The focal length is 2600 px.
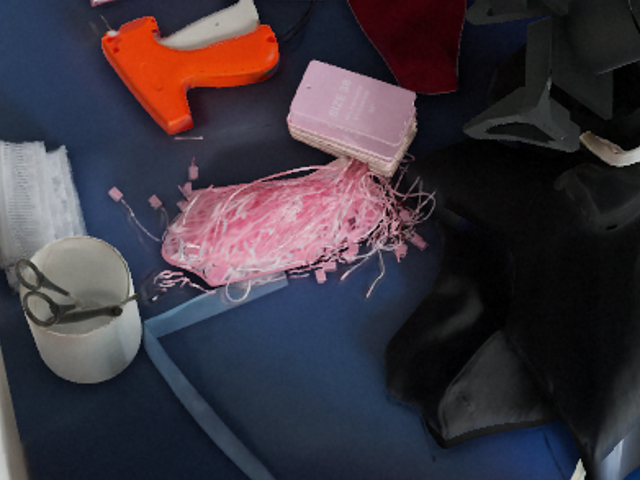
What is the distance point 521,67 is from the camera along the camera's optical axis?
1.965 metres

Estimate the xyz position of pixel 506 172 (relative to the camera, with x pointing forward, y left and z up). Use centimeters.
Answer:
(190.6, -13.7, 4.9)

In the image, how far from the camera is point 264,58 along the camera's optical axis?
6.492 feet

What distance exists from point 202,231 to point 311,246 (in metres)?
0.082

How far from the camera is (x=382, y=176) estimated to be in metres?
1.950

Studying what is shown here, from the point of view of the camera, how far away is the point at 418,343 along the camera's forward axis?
1.873m

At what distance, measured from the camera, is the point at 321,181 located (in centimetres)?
193.6

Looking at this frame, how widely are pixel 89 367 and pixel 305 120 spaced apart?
9.88 inches

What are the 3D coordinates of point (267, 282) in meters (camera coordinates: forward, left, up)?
(1.919, 0.039, -0.031)

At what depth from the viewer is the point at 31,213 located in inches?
75.71

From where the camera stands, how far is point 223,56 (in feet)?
6.498

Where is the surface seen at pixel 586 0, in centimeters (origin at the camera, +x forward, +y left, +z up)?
(175.6, -18.1, 16.2)

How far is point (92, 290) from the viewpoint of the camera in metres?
1.917

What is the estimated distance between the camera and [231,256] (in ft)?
6.260
